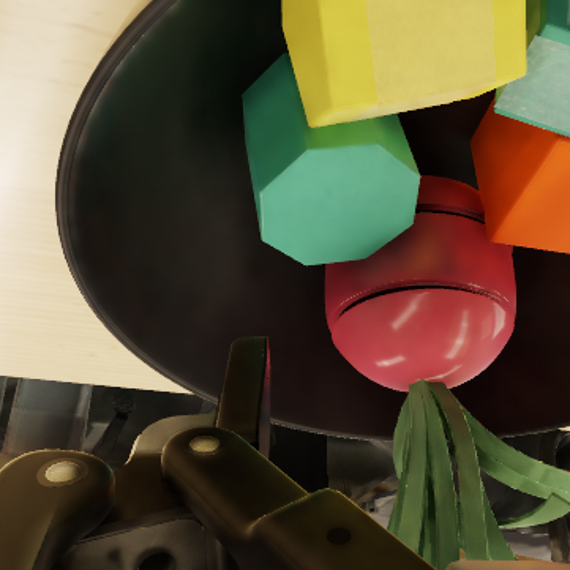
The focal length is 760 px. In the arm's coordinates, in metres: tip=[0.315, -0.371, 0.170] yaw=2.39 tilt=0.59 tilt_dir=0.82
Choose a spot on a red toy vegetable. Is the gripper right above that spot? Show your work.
Red toy vegetable: pixel (431, 523)
Going straight down, the gripper lands at: (419, 117)
Offset right in the image ≈ 0.002 m
Offset up in the image ≈ -0.049 m
Image right, in the arm's axes = (cos(yaw), sin(yaw)) = (cos(2.39), sin(2.39)) = (-0.731, 0.683)
Image up, in the arm's axes = (-sin(yaw), cos(yaw)) = (-0.683, -0.731)
Move = offset right × image right + offset up × image up = 0.002 × (-0.731, 0.683) + (-0.049) × (-0.683, -0.731) = (0.032, 0.037) m
Target = tip + move = (0.315, -0.371) + (0.032, 0.037) = (0.347, -0.334) m
Distance to move = √(0.032² + 0.037²) = 0.049 m
Lined up (within 0.02 m)? 0.049 ≥ 0.02, so no
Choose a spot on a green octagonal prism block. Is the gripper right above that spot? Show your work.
Green octagonal prism block: pixel (363, 198)
Going straight down, the gripper lands at: (419, 117)
Offset right in the image ≈ -0.018 m
Offset up in the image ≈ 0.011 m, after correcting for the viewing angle (in raw pixels, the point is below the landing spot)
Image right, in the arm's axes = (cos(yaw), sin(yaw)) = (cos(2.39), sin(2.39)) = (-0.731, 0.683)
Image up, in the arm's axes = (-sin(yaw), cos(yaw)) = (-0.683, -0.731)
Move = offset right × image right + offset up × image up = -0.018 × (-0.731, 0.683) + 0.011 × (-0.683, -0.731) = (0.006, -0.020) m
Target = tip + move = (0.315, -0.371) + (0.006, -0.020) = (0.321, -0.391) m
Distance to move = √(0.006² + (-0.020)²) = 0.021 m
Lined up (within 0.02 m)? 0.021 ≥ 0.02, so no
